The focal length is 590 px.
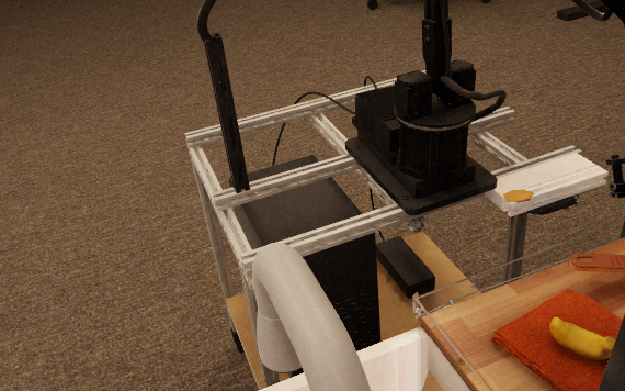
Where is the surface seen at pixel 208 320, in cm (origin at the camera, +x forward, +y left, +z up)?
(135.2, 23.6, -28.2)

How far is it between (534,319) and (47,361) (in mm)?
1104

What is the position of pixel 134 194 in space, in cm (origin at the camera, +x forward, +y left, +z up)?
(181.7, 55.0, 0.3)

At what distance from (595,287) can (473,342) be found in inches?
5.90

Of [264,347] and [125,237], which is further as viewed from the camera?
[125,237]

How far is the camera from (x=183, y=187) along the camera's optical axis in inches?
71.88

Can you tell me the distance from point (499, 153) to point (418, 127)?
0.24 metres

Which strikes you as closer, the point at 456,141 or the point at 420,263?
the point at 456,141

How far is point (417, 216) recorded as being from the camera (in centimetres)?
75.2

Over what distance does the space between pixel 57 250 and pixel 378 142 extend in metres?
1.16

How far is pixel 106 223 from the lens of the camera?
1706 millimetres

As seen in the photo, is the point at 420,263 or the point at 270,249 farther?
the point at 420,263

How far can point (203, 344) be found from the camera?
1.29 m

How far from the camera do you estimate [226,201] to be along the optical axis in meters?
0.81

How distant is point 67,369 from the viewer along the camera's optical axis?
4.185 ft

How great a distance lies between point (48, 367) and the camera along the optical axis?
1286 mm

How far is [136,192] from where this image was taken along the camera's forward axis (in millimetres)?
1827
